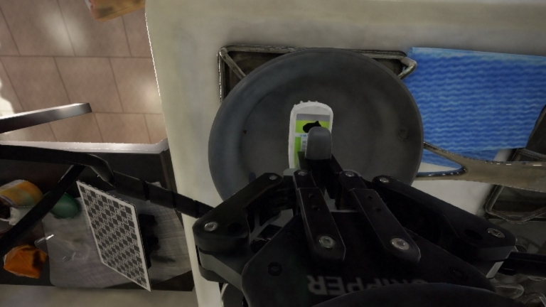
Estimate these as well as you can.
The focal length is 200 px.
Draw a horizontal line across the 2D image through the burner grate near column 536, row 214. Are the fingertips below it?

no

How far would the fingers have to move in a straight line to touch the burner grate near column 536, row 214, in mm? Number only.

335

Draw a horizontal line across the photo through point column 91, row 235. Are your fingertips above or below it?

above

